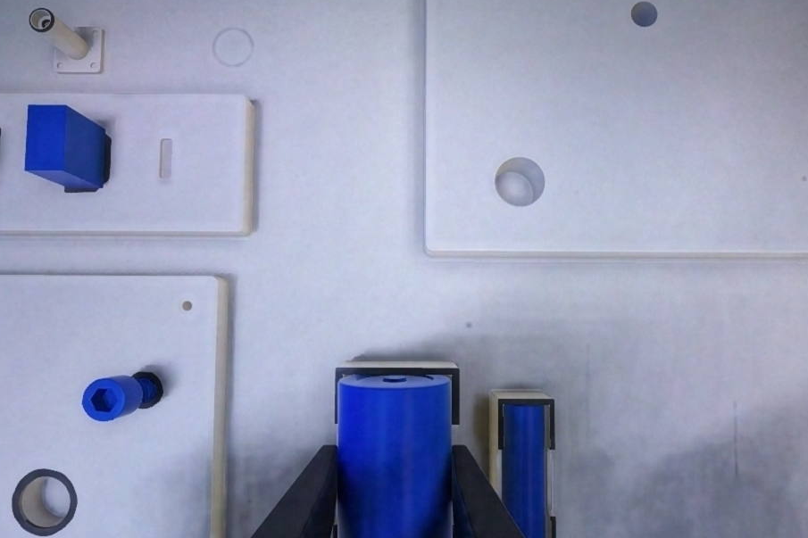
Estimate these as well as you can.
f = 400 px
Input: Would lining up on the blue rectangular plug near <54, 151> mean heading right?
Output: No
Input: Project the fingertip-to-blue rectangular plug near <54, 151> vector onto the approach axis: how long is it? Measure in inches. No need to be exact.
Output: About 2 inches along the axis.
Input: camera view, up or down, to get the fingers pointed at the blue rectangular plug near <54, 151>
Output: Up, in the image.
